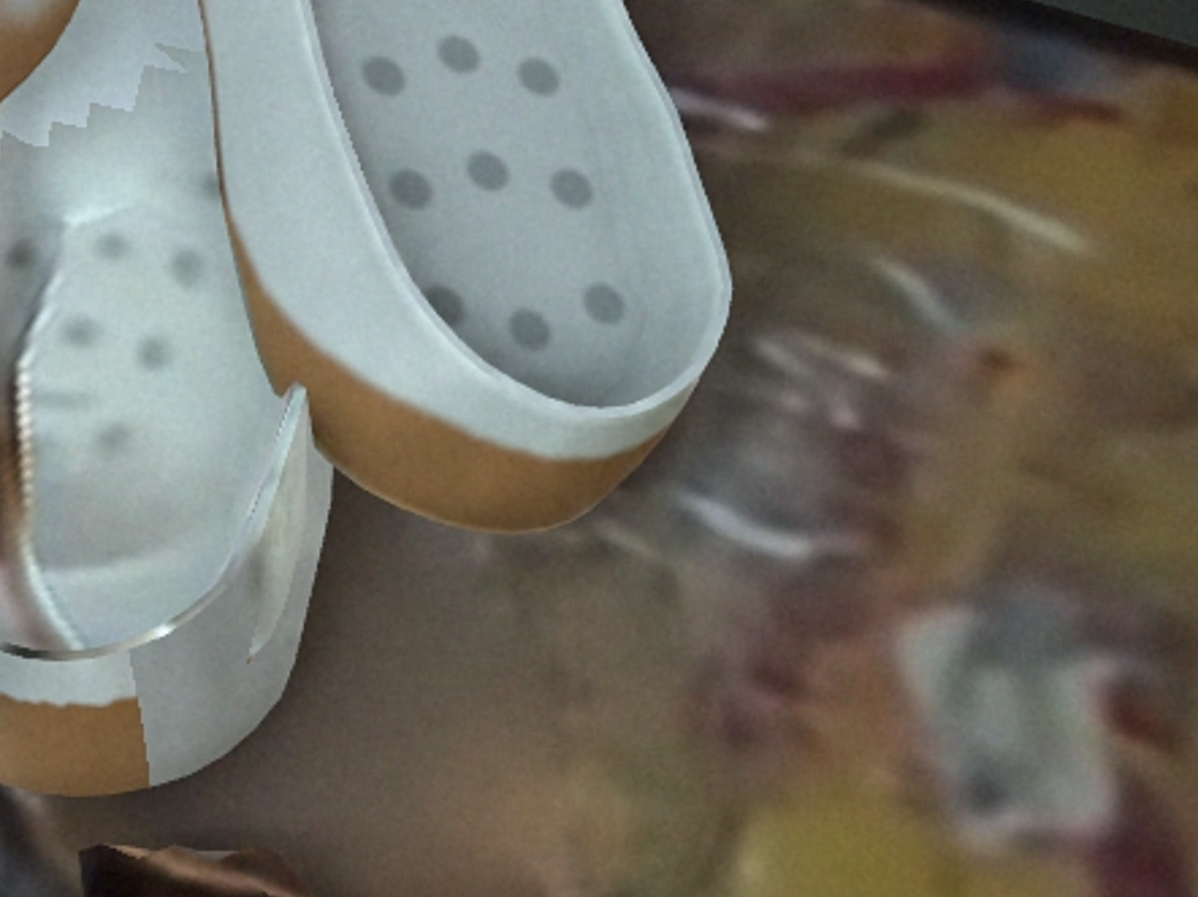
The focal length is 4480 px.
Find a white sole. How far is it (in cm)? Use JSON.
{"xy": [369, 123], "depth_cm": 75.9}
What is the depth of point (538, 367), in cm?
75.1
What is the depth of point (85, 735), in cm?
73.1
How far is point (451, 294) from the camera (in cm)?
75.0
